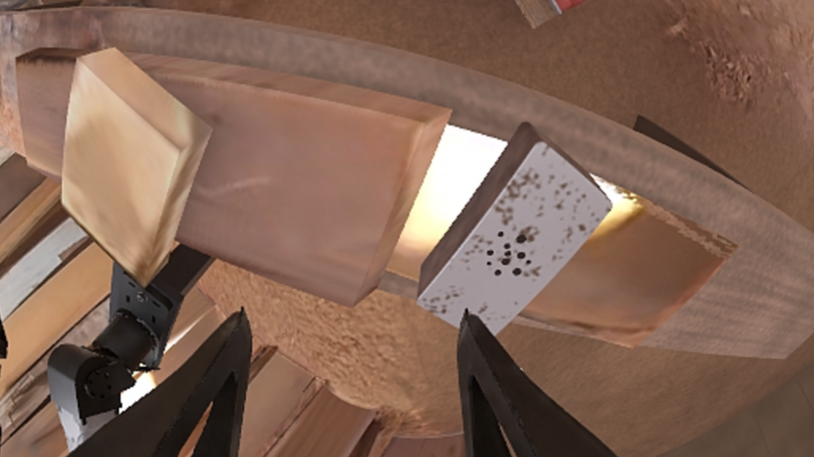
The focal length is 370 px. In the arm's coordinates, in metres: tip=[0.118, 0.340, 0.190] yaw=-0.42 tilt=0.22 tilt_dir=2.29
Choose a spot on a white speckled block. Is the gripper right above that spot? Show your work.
White speckled block: at (484, 238)
Where the gripper would land: (392, 190)
Error right in the picture: about 0.052 m
Error up in the picture: about -0.016 m
Picture right, in the arm's axes = (cos(yaw), sin(yaw)) = (cos(-0.42), sin(-0.42)) = (0.913, -0.408)
Picture up, in the arm's axes = (-sin(yaw), cos(yaw)) = (0.408, 0.913)
Move = error right * picture right + error up * picture up = 0.052 * (0.913, -0.408) + (-0.016) * (0.408, 0.913) = (0.041, -0.036) m
Goal = tip + move = (0.118, 0.340) + (0.041, -0.036) = (0.159, 0.304) m
Length of the move = sqrt(0.041^2 + (-0.036)^2) = 0.055 m
Lined up (within 0.02 m)? 0.055 >= 0.02, so no
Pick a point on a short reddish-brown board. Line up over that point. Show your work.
Short reddish-brown board: at (273, 151)
Where the gripper would land: (392, 190)
Error right in the picture: about -0.069 m
Error up in the picture: about 0.019 m
Picture right, in the arm's axes = (cos(yaw), sin(yaw)) = (cos(-0.42), sin(-0.42)) = (0.913, -0.408)
Picture up, in the arm's axes = (-sin(yaw), cos(yaw)) = (0.408, 0.913)
Move = error right * picture right + error up * picture up = -0.069 * (0.913, -0.408) + 0.019 * (0.408, 0.913) = (-0.055, 0.045) m
Goal = tip + move = (0.118, 0.340) + (-0.055, 0.045) = (0.063, 0.385) m
Length of the move = sqrt((-0.055)^2 + 0.045^2) = 0.071 m
Lined up to begin with (within 0.02 m)? 0.071 >= 0.02, so no
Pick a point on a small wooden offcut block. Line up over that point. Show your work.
Small wooden offcut block: at (157, 146)
Where the gripper would land: (392, 190)
Error right in the picture: about -0.124 m
Error up in the picture: about 0.031 m
Picture right, in the arm's axes = (cos(yaw), sin(yaw)) = (cos(-0.42), sin(-0.42)) = (0.913, -0.408)
Picture up, in the arm's axes = (-sin(yaw), cos(yaw)) = (0.408, 0.913)
Move = error right * picture right + error up * picture up = -0.124 * (0.913, -0.408) + 0.031 * (0.408, 0.913) = (-0.101, 0.079) m
Goal = tip + move = (0.118, 0.340) + (-0.101, 0.079) = (0.017, 0.419) m
Length of the move = sqrt((-0.101)^2 + 0.079^2) = 0.128 m
Lined up to begin with (within 0.02 m)? 0.128 >= 0.02, so no
